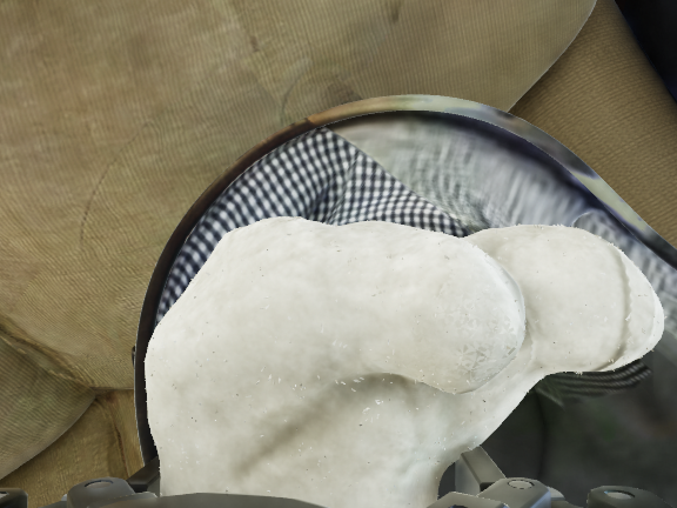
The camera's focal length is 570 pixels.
Quick one: point (29, 101) nearer the lens than point (522, 463)? (yes/no)
Answer: yes
Camera distance of point (394, 71)?
Answer: 0.50 metres
Q: distance between point (394, 71) and point (283, 490)?
Answer: 0.44 metres
which one closer to camera, point (609, 476) or point (283, 490)?
Answer: point (283, 490)
What distance separates point (373, 169) from the camera?
Answer: 0.38 metres
Find the depth of point (11, 133).
Answer: 0.44 metres
What's the 3D distance point (609, 476) to point (11, 133)?
Answer: 0.58 metres
